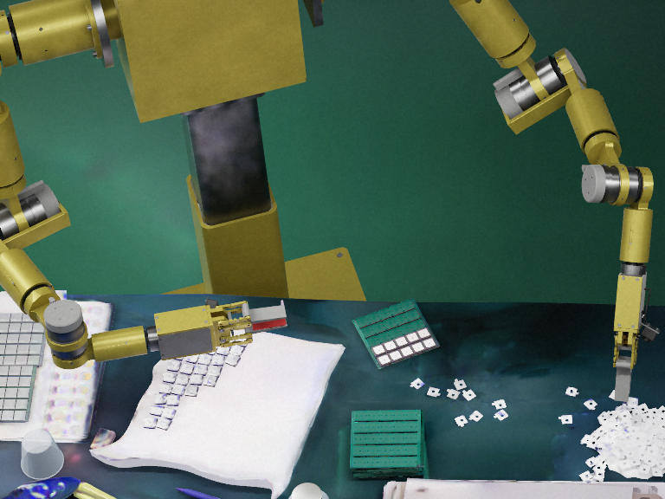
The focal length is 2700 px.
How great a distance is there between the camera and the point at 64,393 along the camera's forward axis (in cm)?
470.2

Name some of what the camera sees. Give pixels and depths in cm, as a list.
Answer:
- green slotted board [409,344]: 471.8 cm

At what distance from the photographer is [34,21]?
4.451m

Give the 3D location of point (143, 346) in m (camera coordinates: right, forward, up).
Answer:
(-0.312, 4.460, -0.161)

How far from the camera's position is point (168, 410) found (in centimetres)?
462.0

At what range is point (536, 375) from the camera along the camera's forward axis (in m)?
4.662

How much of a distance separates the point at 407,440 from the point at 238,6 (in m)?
0.780

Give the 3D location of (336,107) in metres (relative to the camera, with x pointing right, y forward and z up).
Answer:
(0.009, 6.158, 0.322)

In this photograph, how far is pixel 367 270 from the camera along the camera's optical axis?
5.839 m

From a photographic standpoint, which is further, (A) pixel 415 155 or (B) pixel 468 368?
(A) pixel 415 155

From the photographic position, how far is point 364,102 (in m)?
6.162

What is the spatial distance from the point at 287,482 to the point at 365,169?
1623mm

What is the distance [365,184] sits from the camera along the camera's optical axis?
600.0 cm

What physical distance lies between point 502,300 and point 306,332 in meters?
1.080

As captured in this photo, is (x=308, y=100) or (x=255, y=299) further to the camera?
(x=308, y=100)

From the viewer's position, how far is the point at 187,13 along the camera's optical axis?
14.607 ft

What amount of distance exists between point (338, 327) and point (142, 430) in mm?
406

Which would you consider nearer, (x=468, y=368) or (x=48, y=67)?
(x=468, y=368)
